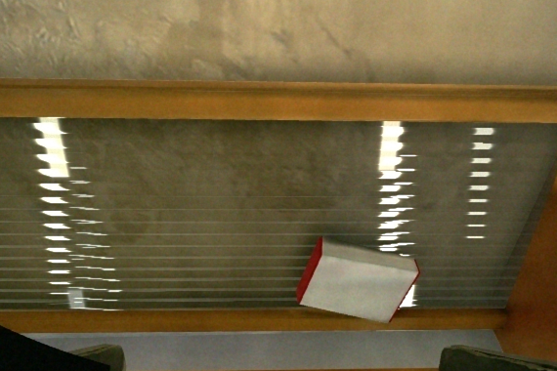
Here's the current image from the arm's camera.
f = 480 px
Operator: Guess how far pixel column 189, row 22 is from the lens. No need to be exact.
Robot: 9 in
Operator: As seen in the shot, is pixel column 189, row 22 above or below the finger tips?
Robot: above
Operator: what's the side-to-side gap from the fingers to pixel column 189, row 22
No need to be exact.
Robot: left 2 in
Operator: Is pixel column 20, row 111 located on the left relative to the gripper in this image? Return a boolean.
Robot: true
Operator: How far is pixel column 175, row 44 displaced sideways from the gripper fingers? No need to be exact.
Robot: left 2 in
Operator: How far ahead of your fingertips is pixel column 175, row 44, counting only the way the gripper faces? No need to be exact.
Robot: 6 in
